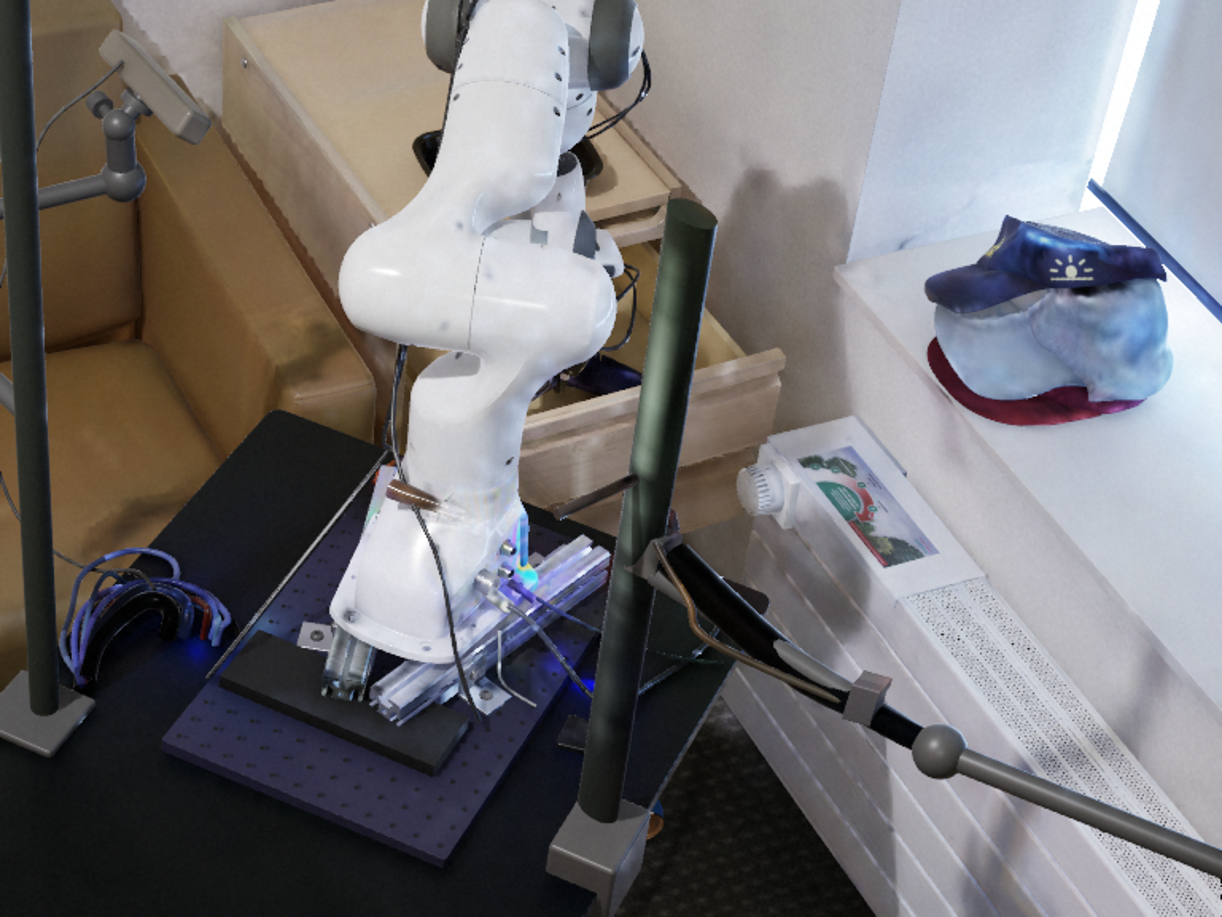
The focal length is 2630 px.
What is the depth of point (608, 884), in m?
2.423
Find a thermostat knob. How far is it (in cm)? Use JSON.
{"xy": [756, 497], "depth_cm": 313.4}
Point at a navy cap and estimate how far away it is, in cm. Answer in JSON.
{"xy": [1004, 273], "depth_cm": 299.6}
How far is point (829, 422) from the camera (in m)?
3.206
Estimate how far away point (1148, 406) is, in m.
3.023
